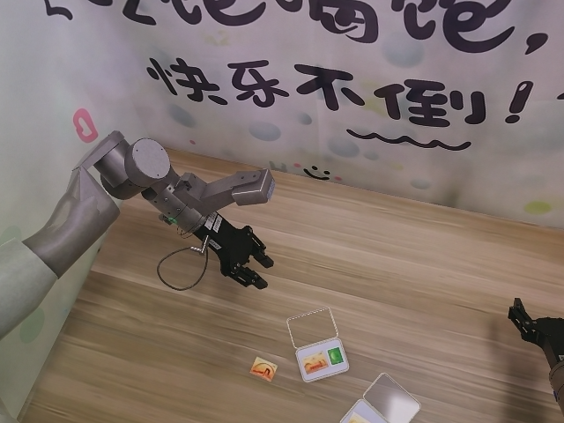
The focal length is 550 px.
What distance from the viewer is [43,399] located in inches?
37.38

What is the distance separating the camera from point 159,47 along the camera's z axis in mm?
858

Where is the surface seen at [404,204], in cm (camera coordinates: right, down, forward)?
(24.0, -1.3, 107.7)

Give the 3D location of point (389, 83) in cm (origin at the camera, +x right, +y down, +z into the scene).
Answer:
(15.1, -18.1, 78.0)

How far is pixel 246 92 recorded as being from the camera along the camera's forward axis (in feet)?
2.983

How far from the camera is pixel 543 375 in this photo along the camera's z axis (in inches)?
35.74

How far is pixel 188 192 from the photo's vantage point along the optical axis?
0.759 metres

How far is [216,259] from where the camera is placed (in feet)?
3.448

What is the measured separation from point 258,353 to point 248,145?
15.44 inches

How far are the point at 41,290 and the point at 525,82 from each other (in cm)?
66.3

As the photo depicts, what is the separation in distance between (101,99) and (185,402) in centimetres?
54.3

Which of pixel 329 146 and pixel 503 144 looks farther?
pixel 329 146

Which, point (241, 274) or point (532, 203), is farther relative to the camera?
point (532, 203)

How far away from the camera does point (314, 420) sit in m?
0.901

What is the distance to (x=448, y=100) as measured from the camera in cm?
76.6

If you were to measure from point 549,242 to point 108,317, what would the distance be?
82.3 cm
